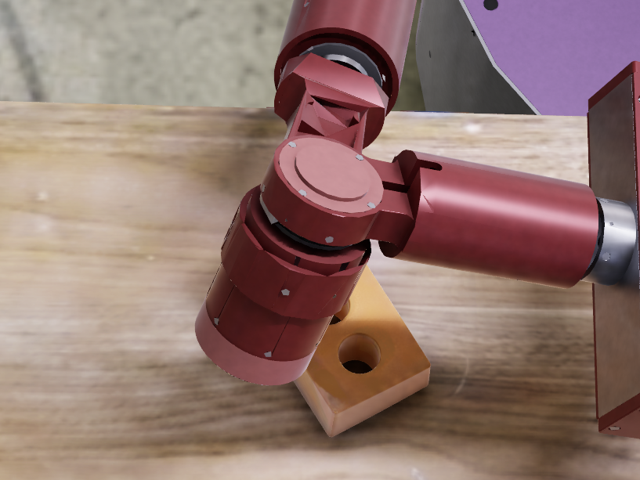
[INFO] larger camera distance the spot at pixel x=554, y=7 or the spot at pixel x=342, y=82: the spot at pixel x=554, y=7
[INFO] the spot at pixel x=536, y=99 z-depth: 1839mm
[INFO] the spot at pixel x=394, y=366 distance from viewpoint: 1115mm
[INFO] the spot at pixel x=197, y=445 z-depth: 1136mm
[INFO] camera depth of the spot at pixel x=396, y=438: 1141mm
